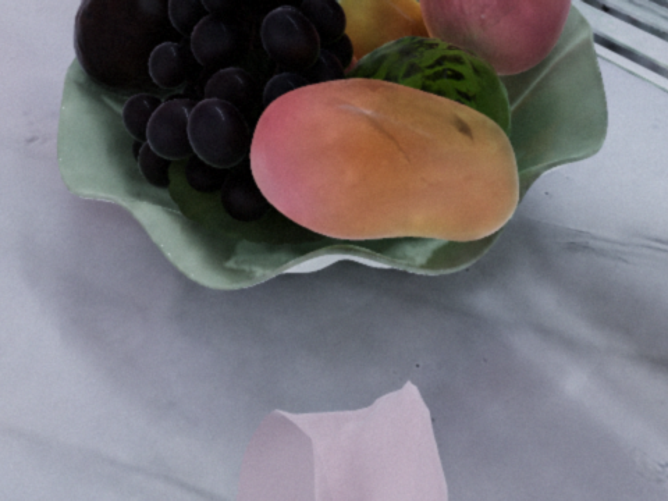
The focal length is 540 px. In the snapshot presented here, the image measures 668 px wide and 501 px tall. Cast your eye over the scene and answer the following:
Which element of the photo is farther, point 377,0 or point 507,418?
point 377,0

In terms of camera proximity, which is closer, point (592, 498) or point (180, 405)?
point (592, 498)

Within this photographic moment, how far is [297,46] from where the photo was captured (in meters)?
0.175

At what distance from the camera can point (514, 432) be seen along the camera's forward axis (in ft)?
0.636

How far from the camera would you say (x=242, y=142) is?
175 millimetres

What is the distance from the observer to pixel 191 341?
0.228 metres

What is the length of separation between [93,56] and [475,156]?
0.156m

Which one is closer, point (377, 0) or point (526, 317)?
point (526, 317)

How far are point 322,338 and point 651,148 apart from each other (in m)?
0.192

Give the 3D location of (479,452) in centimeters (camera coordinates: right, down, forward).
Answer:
(5.2, 7.3, 19.1)

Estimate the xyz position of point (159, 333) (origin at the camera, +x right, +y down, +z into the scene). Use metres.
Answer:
(-0.073, 0.035, 0.232)

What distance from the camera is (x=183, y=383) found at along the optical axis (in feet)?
0.714

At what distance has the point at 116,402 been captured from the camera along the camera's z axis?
21.6cm

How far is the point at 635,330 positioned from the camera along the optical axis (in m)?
0.211

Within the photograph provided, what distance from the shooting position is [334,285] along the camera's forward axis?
0.236 metres

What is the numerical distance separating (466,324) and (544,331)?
0.031 m

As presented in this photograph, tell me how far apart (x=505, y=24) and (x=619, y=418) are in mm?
154
